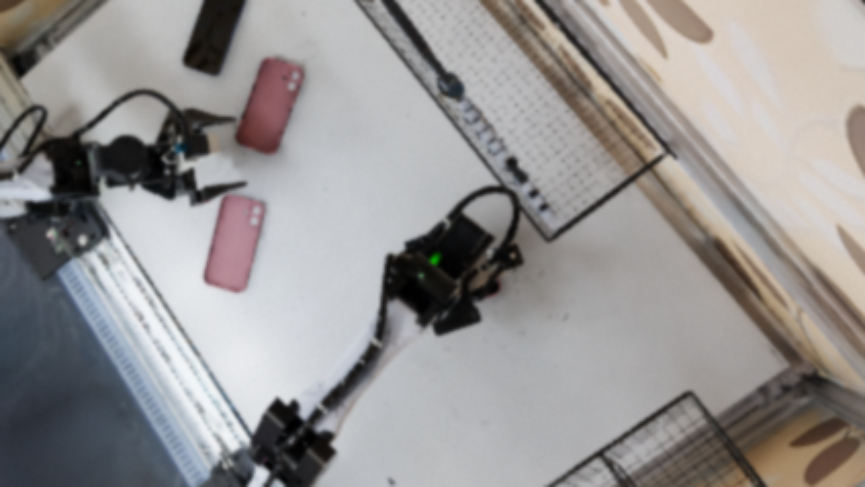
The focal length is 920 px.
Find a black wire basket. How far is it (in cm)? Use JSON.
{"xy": [667, 150], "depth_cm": 88.0}
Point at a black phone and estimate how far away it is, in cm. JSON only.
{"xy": [219, 33], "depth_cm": 151.2}
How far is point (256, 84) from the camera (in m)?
1.492
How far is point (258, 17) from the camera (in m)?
1.506
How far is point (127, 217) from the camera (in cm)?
153.7
